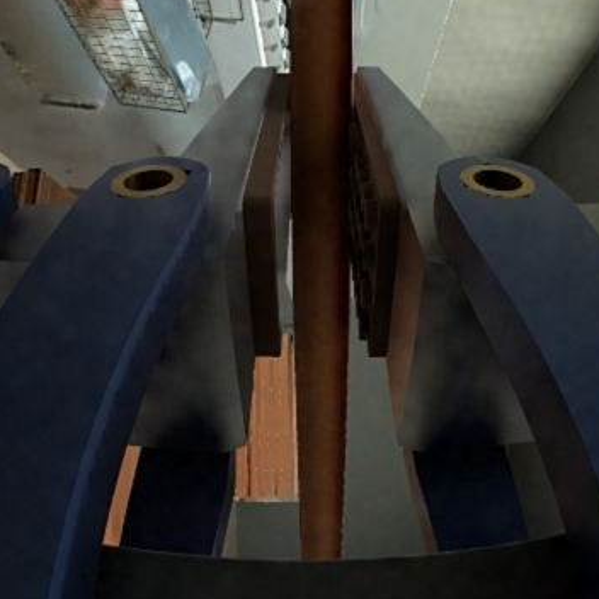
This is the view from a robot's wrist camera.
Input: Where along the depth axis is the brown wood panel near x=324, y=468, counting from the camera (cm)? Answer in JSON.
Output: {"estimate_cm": 9.9}
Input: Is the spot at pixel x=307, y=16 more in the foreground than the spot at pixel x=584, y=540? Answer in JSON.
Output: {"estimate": false}
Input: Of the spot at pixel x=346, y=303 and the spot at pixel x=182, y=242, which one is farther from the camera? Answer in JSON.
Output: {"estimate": "spot at pixel x=346, y=303"}
